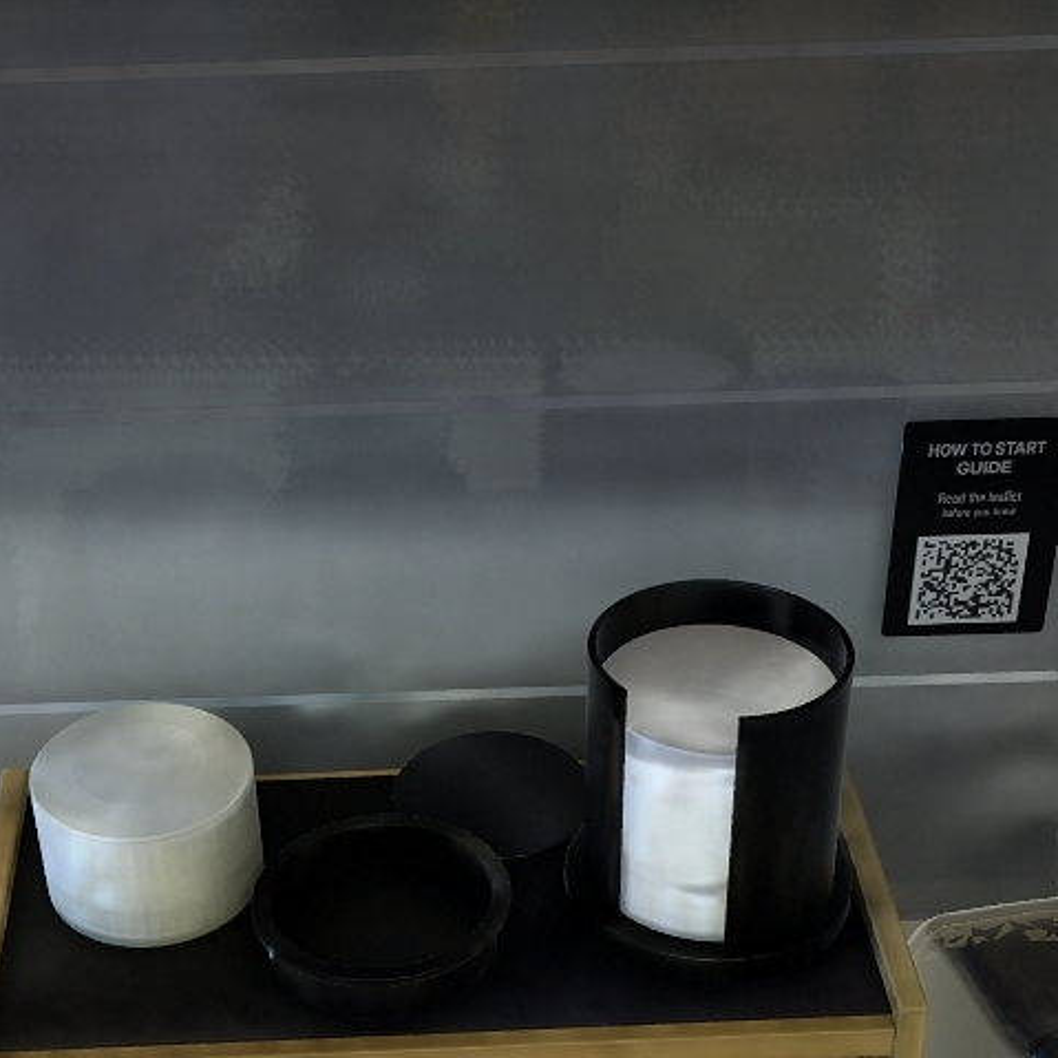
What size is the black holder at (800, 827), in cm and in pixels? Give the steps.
Real size ≈ 10.8 cm
Edges: (707, 982), (711, 578)
Size in the image = √((711 - 707)² + (982 - 578)²) = 404 px
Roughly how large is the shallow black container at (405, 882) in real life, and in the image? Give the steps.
Real size ≈ 6.8 cm
Edges: (252, 918), (505, 918)
Size in the image = 505 - 252 = 253 px
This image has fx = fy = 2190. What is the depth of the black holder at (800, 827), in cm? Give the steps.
Distance = focal length · real size / size in the image = 2190 · 10.8 / 404 = 58.5 cm
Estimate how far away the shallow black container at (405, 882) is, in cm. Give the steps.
Distance = focal length · real size / size in the image = 2190 · 6.8 / 253 = 58.9 cm
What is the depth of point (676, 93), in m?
0.576
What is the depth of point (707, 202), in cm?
59.3
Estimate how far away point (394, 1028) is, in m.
0.574
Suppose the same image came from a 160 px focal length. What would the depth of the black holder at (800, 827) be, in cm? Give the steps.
Distance = focal length · real size / size in the image = 160 · 10.8 / 404 = 4.3 cm
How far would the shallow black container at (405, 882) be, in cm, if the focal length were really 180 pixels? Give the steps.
Distance = focal length · real size / size in the image = 180 · 6.8 / 253 = 4.8 cm
